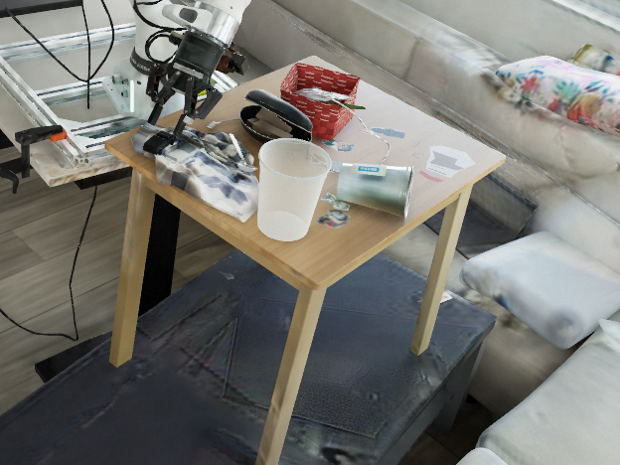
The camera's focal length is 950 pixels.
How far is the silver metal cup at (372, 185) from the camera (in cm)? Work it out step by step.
Actual span ≈ 12.7 cm
Opposite edges: (338, 180), (411, 192)
Span in pixels = √((411 − 338)² + (192 − 180)²) = 74 px
Depth = focal length × actual span / span in pixels = 950 × 12.7 / 74 = 163.0 cm
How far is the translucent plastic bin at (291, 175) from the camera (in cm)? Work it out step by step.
Actual span ≈ 16.5 cm
Opposite edges: (267, 235), (302, 140)
Span in pixels = √((302 − 267)² + (235 − 140)²) = 101 px
Depth = focal length × actual span / span in pixels = 950 × 16.5 / 101 = 155.2 cm
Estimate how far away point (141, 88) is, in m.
2.081
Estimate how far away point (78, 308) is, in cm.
267.0
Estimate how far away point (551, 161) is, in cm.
268.5
